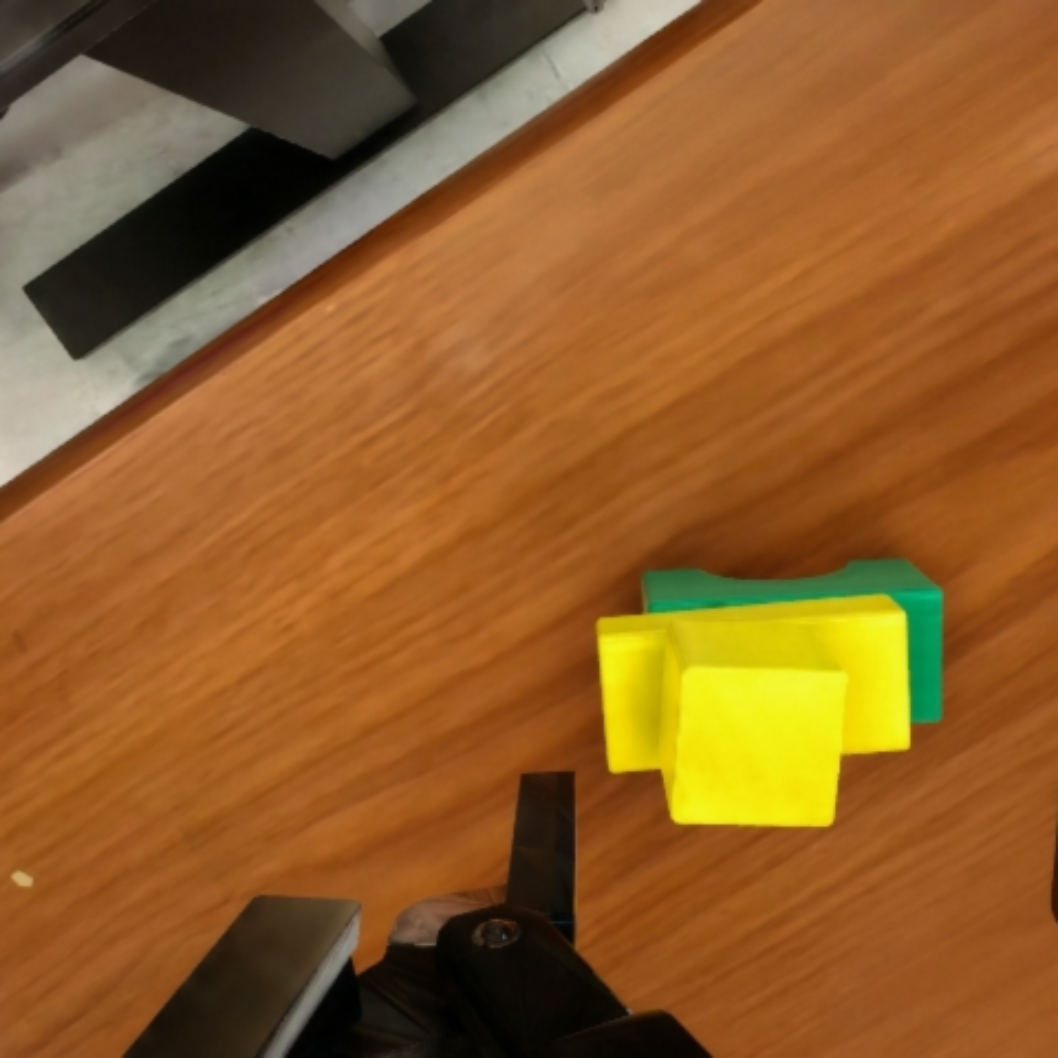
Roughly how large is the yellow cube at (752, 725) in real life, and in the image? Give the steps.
True size ≈ 3.9 cm
Edge pixels: (750, 824), (756, 624)
Size in pixels = √((756 − 750)² + (824 − 624)²) = 200 px
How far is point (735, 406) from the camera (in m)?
0.28
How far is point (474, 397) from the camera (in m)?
0.28
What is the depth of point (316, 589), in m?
0.28
